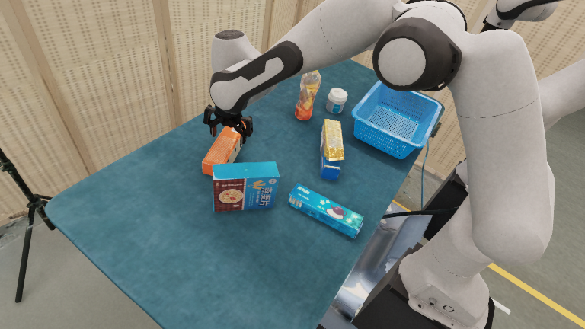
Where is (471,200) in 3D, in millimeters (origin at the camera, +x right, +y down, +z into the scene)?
(306, 62, 529)

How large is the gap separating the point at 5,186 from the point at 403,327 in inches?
64.84

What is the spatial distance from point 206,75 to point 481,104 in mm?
1472

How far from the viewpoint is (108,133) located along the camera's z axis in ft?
5.029

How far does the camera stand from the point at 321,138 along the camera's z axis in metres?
1.098

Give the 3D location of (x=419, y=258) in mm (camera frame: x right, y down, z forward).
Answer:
(299, 222, 732)

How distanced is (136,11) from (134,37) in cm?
10.9

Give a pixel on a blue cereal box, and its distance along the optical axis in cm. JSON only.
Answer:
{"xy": [235, 177], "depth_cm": 75.6}

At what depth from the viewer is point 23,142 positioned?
1277mm

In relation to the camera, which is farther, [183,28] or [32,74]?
[183,28]

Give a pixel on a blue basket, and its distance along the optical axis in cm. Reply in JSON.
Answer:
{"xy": [361, 120], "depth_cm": 106.2}

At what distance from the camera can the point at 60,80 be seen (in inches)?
48.75

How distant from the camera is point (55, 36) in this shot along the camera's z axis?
114.0 centimetres

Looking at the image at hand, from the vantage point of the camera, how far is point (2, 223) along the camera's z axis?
1.417 metres

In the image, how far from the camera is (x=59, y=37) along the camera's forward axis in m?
1.151

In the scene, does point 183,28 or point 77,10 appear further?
point 183,28

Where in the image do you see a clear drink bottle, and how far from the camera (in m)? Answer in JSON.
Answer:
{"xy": [302, 107], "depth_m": 1.140}

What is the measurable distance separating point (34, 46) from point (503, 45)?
1.417 metres

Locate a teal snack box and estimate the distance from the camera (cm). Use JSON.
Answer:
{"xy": [320, 211], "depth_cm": 85.2}

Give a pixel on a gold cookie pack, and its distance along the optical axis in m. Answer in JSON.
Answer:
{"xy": [330, 128], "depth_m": 1.025}

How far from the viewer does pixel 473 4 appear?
1.534 meters
